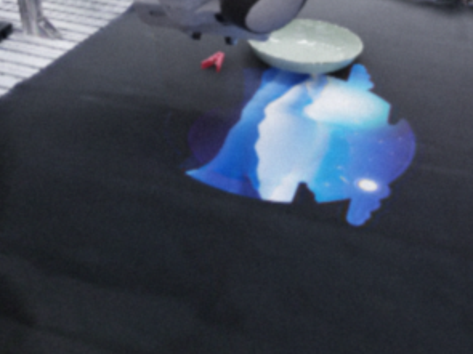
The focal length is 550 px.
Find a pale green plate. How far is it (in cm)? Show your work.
Position in the image: (302, 44)
Edges: (250, 46), (362, 46)
Span in the image = 362 − 250 = 112 px
Physical span ≈ 19.4 cm
Distance from the camera = focal length × physical span ÷ span in the image = 550 × 19.4 ÷ 112 = 95.3 cm
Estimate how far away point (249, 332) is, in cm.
48.3
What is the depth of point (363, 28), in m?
1.10
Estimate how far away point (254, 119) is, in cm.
78.7
